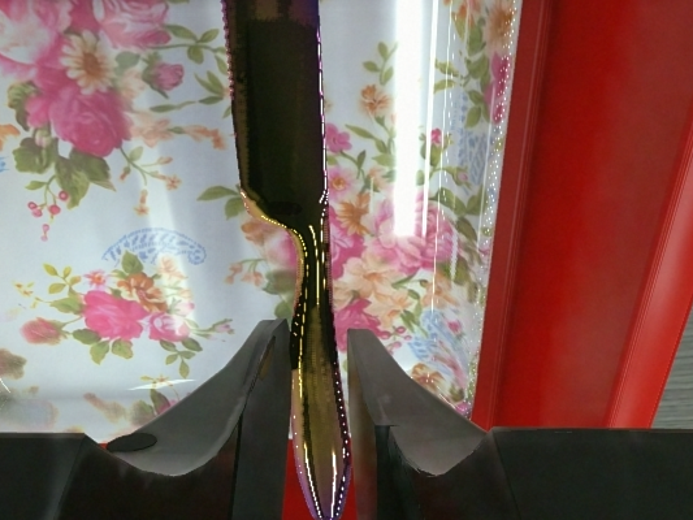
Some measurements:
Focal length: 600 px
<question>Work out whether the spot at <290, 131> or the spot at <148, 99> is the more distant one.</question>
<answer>the spot at <148, 99></answer>
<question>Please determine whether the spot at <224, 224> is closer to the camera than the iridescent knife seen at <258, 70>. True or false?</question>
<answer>false</answer>
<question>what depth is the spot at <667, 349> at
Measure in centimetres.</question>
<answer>~15.1 centimetres</answer>
